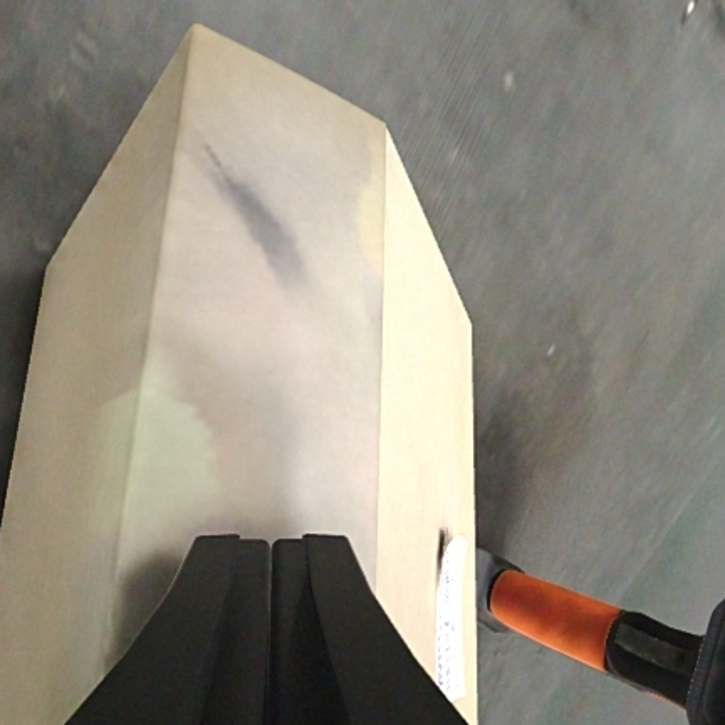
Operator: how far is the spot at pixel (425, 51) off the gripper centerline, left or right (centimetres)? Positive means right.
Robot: +8.8
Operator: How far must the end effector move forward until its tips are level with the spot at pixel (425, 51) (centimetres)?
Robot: 31.7
